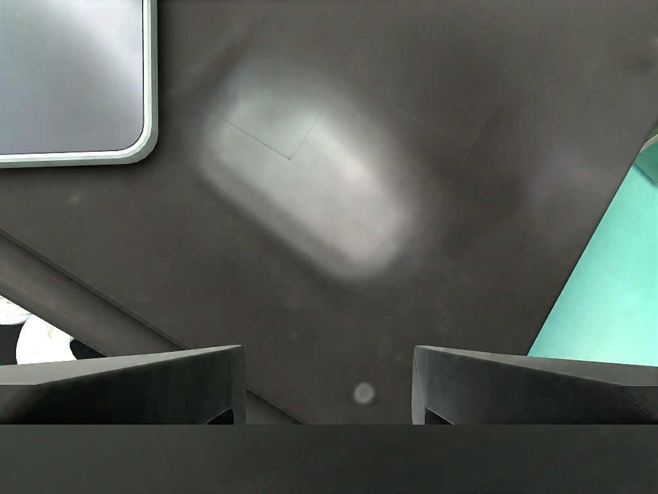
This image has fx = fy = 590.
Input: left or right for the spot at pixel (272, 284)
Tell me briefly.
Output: Hmm, left.
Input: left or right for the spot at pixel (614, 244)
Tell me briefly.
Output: Hmm, right.
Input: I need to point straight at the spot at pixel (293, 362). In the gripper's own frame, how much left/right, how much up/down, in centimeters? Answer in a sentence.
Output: Move the gripper 1.0 centimeters left and 1.9 centimeters down.
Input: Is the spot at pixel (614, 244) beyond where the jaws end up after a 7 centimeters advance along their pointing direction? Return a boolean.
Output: True
